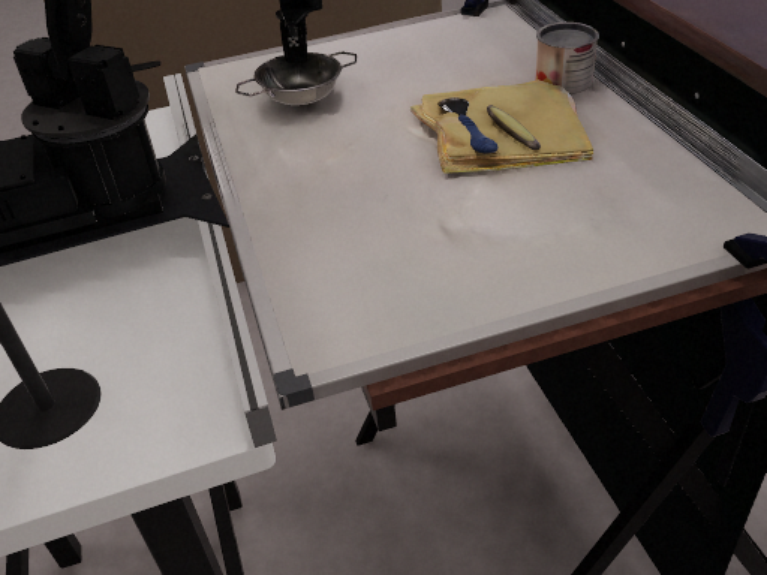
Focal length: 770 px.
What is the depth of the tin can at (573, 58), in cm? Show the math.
Physical size ≈ 6.2 cm
Opposite edges: (536, 57), (594, 59)
Size in pixels = √((594 - 536)² + (59 - 57)²) = 58 px
Distance from the camera = focal length · physical size / size in pixels = 770 · 6.2 / 58 = 82.3 cm
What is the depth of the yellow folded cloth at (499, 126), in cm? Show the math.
Physical size ≈ 14.7 cm
Opposite edges: (437, 134), (577, 118)
Size in pixels = √((577 - 437)² + (134 - 118)²) = 141 px
Distance from the camera = focal length · physical size / size in pixels = 770 · 14.7 / 141 = 80.3 cm
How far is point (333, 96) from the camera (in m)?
0.898
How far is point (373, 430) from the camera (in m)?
1.438
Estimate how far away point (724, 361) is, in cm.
68.6
